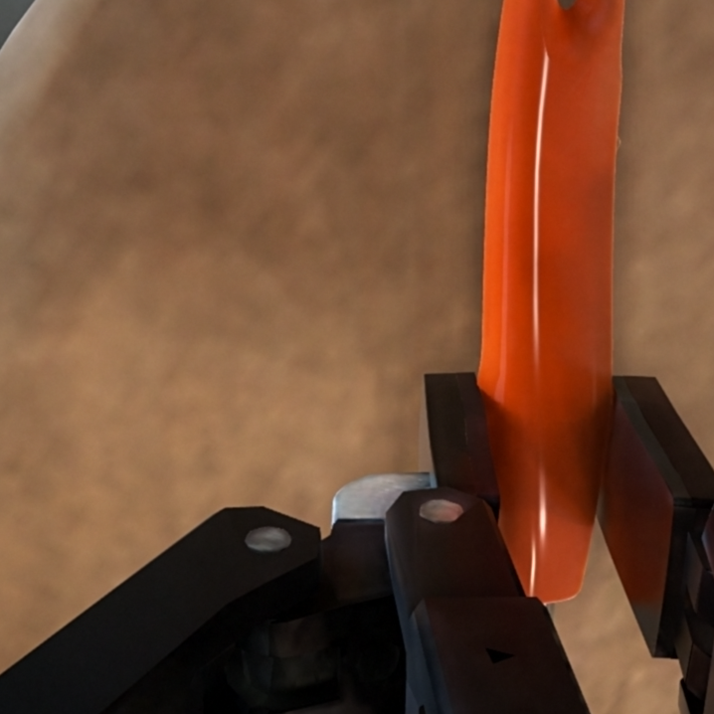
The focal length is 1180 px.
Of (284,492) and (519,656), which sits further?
(284,492)

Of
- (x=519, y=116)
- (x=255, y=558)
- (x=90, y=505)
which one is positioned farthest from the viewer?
(x=90, y=505)

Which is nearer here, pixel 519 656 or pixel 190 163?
pixel 519 656

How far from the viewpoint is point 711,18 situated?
174 millimetres

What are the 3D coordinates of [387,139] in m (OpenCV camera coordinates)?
(0.005, -0.033, 0.179)

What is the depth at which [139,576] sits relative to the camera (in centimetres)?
11.1

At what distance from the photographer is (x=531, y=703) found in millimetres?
89

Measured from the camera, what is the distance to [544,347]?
15.3 centimetres

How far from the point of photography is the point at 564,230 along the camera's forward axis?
0.148 metres

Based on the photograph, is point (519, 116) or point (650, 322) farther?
point (650, 322)

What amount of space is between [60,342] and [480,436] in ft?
0.260

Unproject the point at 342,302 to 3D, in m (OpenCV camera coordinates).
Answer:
(-0.002, -0.009, 0.190)

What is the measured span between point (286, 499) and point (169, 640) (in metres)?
0.104

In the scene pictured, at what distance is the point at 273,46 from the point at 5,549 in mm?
101

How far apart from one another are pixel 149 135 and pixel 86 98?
1.1cm

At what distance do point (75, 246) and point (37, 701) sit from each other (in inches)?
4.04

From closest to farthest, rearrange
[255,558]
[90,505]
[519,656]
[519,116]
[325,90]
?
[519,656], [255,558], [519,116], [325,90], [90,505]

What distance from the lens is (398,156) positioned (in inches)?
7.10

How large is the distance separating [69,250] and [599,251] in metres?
0.083

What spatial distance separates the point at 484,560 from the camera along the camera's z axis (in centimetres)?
11.5

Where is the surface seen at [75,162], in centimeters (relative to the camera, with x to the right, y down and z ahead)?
(-4.3, -3.0, 17.9)

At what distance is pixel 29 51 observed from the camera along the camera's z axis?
6.89 inches

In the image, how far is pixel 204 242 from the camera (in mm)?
185
